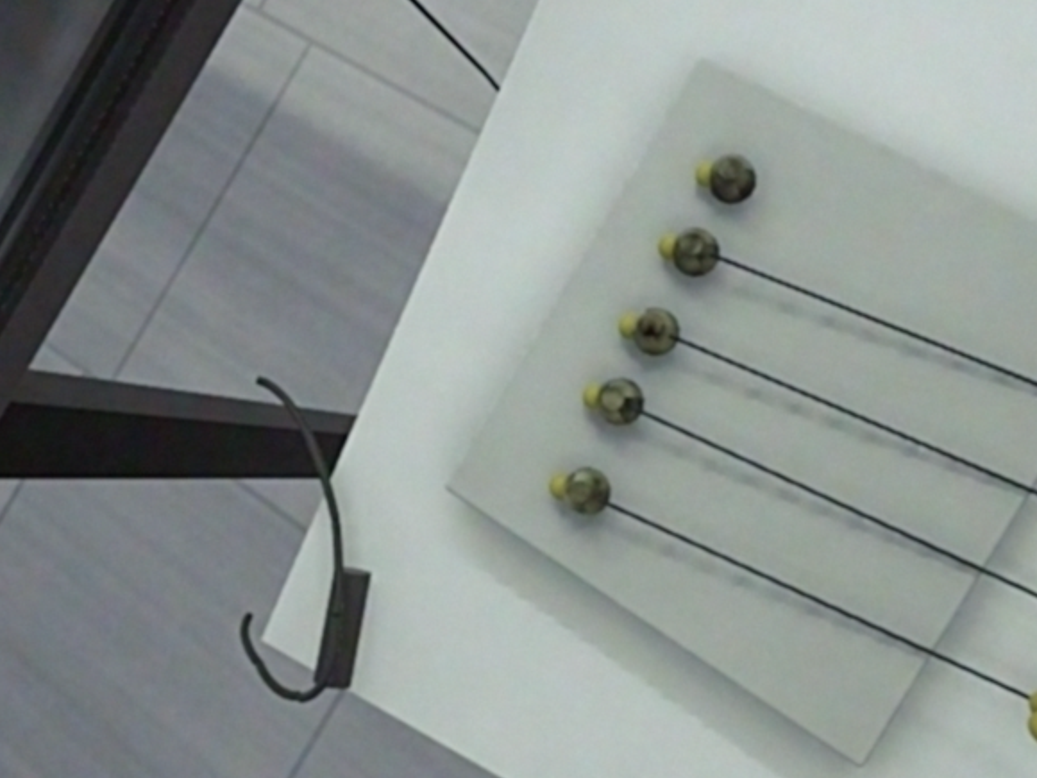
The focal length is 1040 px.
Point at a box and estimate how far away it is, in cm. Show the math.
Location: (816, 422)
Edges: (719, 674), (1001, 201)
Size in pixels = sqrt((1001 - 719)**2 + (674 - 201)**2) = 551 px
Actual size ~ 19.0 cm
Distance from the camera = focal length * actual size / size in pixels = 1040 * 19.0 / 551 = 35.9 cm
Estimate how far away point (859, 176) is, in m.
0.372
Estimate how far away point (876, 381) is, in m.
0.361
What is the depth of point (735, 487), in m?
0.369
